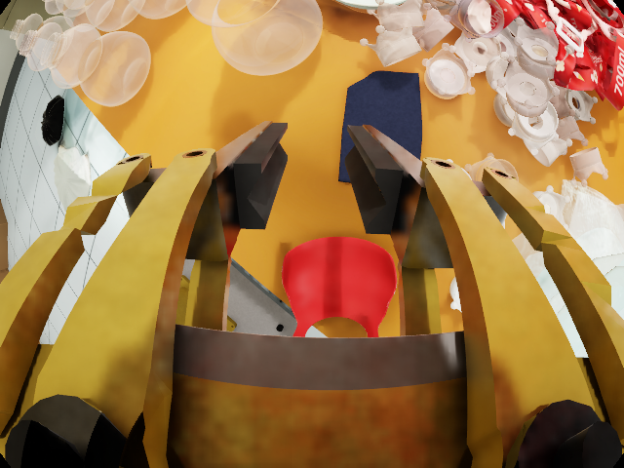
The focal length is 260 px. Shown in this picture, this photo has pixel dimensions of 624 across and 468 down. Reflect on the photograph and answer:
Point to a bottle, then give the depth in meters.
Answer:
(116,73), 0.193 meters

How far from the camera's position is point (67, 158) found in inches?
24.92

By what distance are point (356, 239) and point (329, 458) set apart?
0.219 meters

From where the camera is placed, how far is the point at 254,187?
0.254 feet

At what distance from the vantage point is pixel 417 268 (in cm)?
6.5

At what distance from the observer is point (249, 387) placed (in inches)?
0.69

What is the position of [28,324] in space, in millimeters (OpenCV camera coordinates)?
(-29, 9, 15)

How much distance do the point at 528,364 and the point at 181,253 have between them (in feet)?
0.117

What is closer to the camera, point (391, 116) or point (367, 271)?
point (391, 116)

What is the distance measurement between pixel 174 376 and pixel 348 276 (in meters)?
0.238

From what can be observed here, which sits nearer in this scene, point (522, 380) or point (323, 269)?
point (522, 380)

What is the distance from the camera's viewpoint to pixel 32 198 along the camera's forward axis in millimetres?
782

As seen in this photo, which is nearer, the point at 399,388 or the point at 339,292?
the point at 399,388

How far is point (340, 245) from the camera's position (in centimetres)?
23.8

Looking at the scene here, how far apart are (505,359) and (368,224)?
6.1 cm

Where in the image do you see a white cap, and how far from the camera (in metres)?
[446,71], 0.184 metres

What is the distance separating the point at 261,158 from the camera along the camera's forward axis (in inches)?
2.68

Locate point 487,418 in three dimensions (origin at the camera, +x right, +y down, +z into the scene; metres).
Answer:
(0.012, 0.012, 0.012)

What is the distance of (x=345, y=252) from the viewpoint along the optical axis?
0.792 feet
